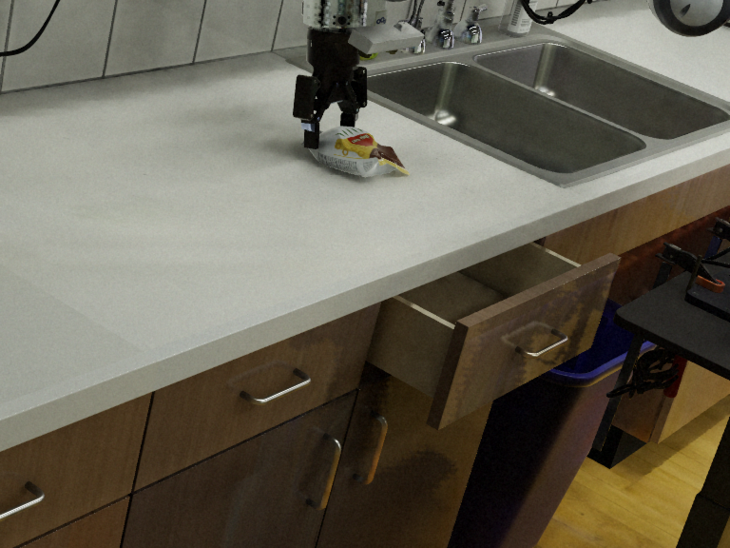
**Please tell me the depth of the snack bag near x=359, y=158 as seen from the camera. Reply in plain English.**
Estimated at 216 cm.

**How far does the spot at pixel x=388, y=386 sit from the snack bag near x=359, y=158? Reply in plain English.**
It comes to 32 cm.

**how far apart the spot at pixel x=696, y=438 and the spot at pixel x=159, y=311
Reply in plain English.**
The distance is about 224 cm.

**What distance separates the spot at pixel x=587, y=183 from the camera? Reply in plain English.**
The depth is 241 cm.

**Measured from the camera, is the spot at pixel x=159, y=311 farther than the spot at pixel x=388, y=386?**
no

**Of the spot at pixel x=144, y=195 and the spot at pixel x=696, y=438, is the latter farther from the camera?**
yes

